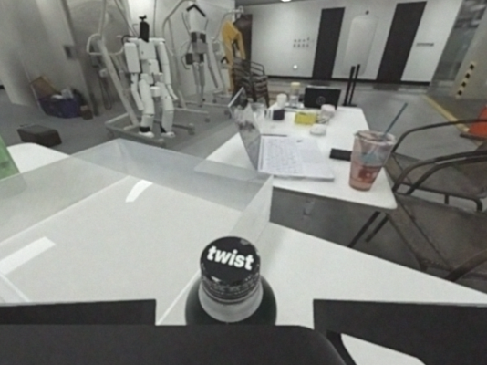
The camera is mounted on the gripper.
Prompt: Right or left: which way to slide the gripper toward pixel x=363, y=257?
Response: From what I can see, right.

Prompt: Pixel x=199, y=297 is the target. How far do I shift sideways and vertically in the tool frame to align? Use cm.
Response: Go 2.3 cm left and 1.1 cm down.

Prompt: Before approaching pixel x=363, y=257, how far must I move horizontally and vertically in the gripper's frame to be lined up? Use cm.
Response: It's 17.2 cm right and 2.4 cm down.

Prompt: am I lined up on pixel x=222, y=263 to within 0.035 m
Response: Yes.

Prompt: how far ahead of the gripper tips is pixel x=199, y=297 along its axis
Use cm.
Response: 4.7 cm more.

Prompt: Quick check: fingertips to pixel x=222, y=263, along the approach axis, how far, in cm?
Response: Around 3.0 cm forward.

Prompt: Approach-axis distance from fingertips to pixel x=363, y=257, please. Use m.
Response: Estimated 0.203 m.

